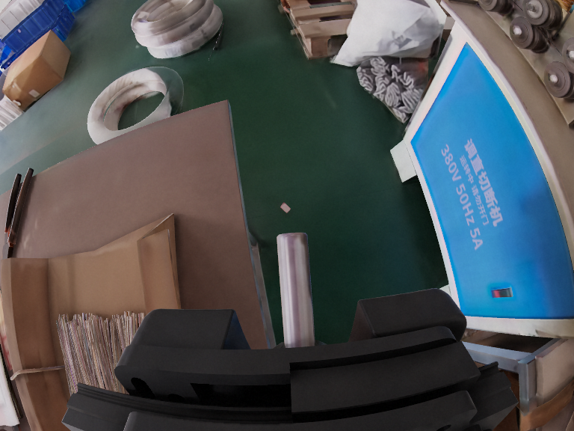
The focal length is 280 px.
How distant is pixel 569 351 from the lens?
0.281m

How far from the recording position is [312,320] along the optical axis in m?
0.135

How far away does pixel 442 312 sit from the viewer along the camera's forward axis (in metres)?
0.043

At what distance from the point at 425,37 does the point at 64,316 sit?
122.3 cm

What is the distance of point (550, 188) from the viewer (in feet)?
1.079

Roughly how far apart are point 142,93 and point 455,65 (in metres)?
1.355

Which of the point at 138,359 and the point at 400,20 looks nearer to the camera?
the point at 138,359

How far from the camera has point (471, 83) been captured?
18.79 inches

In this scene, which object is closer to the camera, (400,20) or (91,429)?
(91,429)

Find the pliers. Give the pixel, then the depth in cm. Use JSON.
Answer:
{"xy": [9, 239], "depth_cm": 28.0}

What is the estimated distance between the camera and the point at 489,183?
51.1cm

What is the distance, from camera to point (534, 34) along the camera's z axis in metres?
0.279

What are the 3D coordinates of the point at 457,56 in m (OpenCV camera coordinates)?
(0.400, -0.372, 0.489)

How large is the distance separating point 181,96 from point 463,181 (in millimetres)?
1099

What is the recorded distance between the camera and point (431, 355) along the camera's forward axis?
36 millimetres

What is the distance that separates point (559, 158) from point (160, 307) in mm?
583

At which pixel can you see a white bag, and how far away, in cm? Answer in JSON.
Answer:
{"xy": [426, 20], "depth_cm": 70.4}

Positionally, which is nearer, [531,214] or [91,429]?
[91,429]

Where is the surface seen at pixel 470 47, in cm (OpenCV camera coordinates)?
(39.8, -36.4, 43.2)
